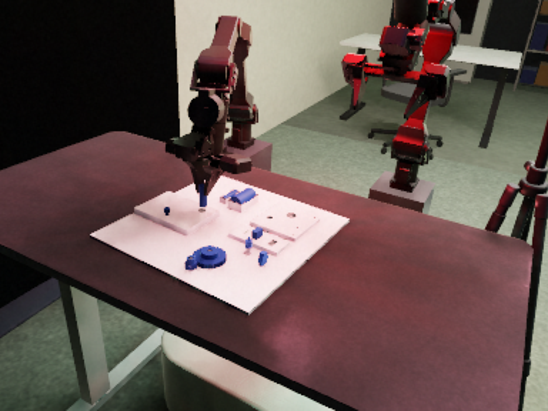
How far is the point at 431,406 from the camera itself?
616 millimetres

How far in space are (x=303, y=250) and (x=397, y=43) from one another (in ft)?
1.344

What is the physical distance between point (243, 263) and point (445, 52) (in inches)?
27.04

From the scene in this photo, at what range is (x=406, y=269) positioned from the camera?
890 millimetres

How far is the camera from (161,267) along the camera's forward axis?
0.842m

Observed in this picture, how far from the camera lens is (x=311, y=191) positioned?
3.814ft

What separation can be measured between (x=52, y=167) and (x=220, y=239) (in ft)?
1.828

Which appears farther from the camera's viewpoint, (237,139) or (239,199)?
(237,139)

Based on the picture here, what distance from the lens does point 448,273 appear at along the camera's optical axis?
0.885 m

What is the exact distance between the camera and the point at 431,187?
1.229 metres

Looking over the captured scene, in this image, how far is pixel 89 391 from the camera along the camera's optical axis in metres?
1.529

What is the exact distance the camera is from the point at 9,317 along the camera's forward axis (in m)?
1.913

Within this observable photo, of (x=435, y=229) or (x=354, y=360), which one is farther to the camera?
(x=435, y=229)

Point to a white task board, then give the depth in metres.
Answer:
[291,241], 0.941 metres

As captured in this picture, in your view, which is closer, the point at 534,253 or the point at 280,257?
the point at 280,257

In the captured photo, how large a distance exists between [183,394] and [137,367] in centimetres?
36.4

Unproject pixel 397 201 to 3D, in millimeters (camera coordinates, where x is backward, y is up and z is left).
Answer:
(-1180, 9, -311)

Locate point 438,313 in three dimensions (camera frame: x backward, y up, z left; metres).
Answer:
(-0.781, -0.180, -0.275)

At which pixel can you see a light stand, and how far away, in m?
(528, 187), 0.963 m
